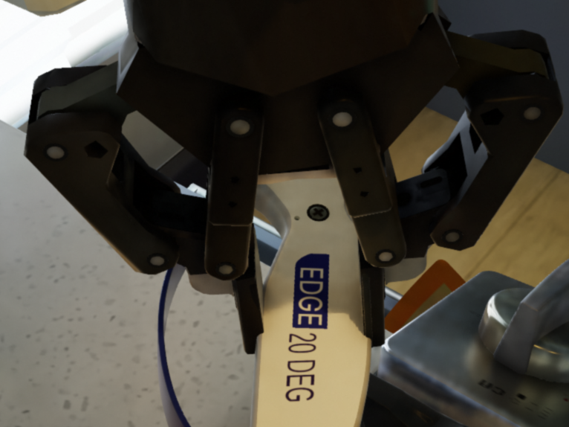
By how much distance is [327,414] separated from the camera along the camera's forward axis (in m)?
0.386

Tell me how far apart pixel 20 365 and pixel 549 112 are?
0.316m

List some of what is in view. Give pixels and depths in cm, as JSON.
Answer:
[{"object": "range knob", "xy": [526, 329], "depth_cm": 55.1}]

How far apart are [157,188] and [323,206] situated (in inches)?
2.84

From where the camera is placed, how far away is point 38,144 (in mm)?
341

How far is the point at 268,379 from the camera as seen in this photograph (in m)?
0.392

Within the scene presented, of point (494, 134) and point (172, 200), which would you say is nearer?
point (494, 134)

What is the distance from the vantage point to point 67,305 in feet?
2.001

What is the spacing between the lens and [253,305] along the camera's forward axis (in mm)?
394

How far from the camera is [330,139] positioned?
0.338 meters

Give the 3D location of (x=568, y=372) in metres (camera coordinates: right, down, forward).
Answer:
(0.116, 0.065, 0.559)

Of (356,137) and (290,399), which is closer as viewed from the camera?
(356,137)

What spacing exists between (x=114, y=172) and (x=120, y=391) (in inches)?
8.89

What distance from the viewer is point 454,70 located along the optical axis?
33.4cm

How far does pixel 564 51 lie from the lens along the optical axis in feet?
6.266

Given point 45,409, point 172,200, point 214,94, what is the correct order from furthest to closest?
point 45,409 → point 172,200 → point 214,94

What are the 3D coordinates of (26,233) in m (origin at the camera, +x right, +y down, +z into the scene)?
(-0.121, 0.009, 0.642)

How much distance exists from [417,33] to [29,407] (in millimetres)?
306
